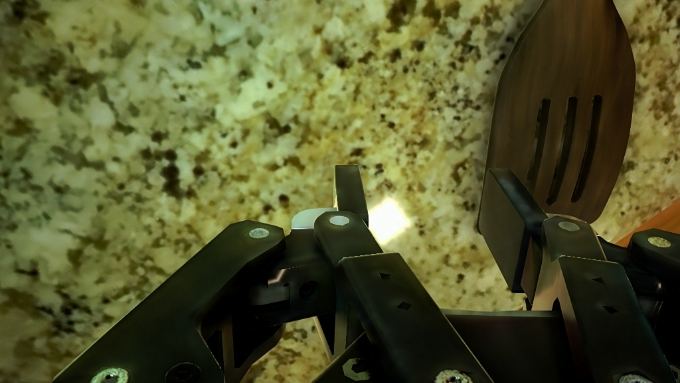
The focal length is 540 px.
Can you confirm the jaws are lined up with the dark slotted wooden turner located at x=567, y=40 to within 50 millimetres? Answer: no
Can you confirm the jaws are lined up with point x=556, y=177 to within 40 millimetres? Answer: no
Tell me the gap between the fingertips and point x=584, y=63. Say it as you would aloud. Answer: one hundred twenty-nine millimetres
